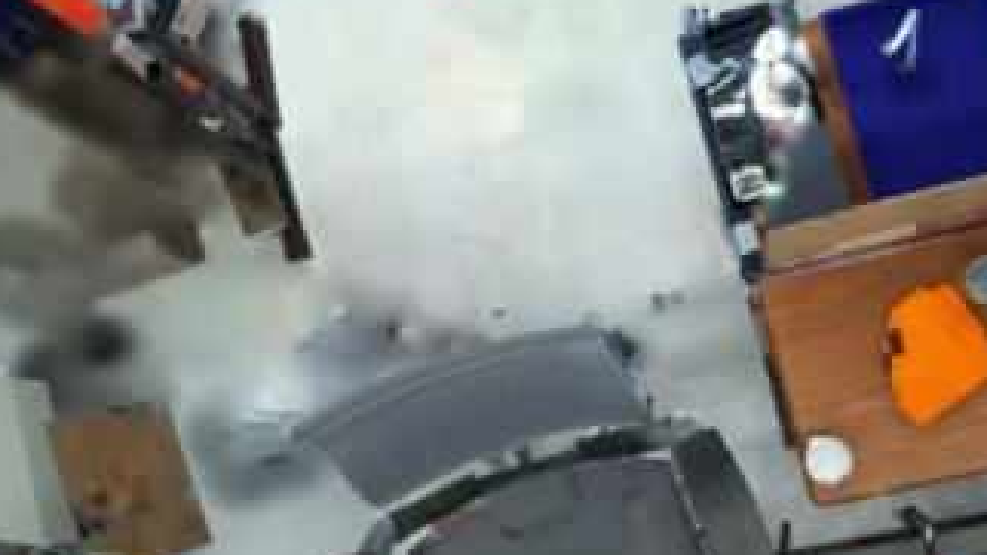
[request] Is the orange folded cloth at x=918, y=348's width under 0.064 m? (yes/no)
[reply] No.
[request] The cardboard sheet at x=801, y=246 is how far from the camera in metres? Round it. Number only.
[reply] 2.1
